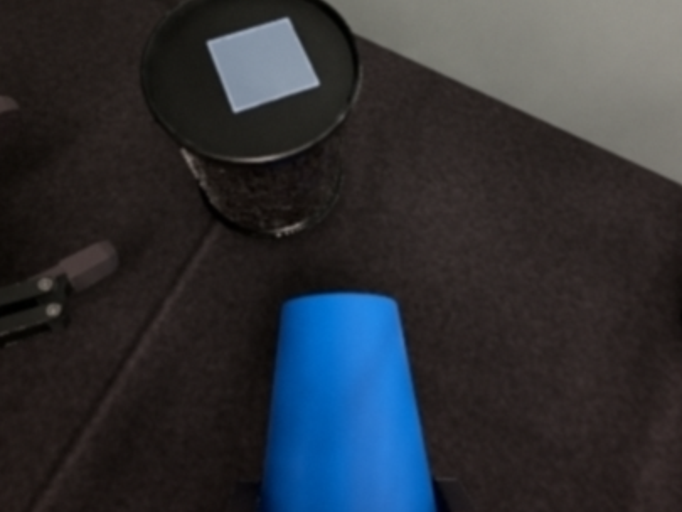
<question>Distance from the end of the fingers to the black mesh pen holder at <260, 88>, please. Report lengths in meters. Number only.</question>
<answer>0.150</answer>
